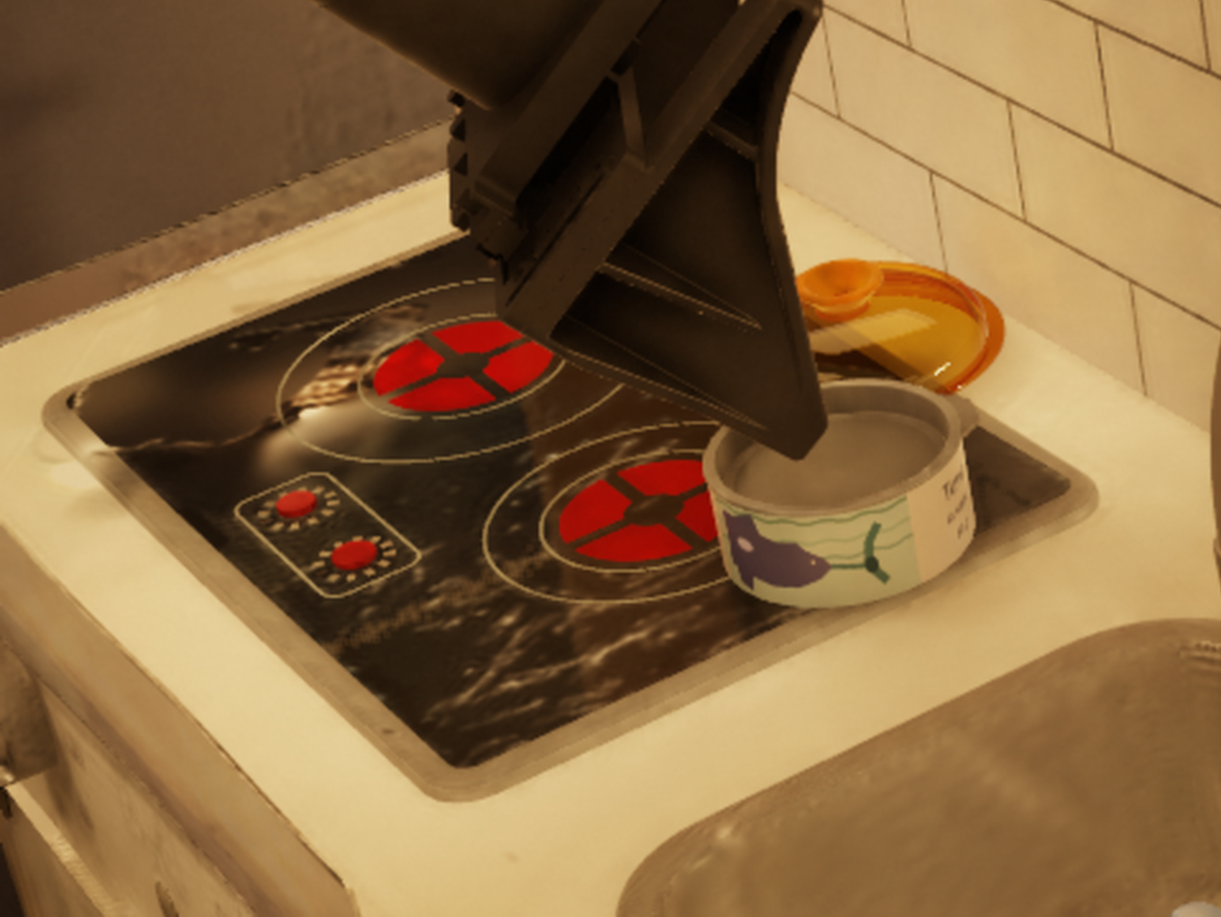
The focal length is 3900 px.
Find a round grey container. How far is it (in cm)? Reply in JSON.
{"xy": [892, 478], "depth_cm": 97.5}
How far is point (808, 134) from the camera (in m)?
1.163
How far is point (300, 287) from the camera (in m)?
1.183
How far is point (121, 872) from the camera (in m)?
1.086
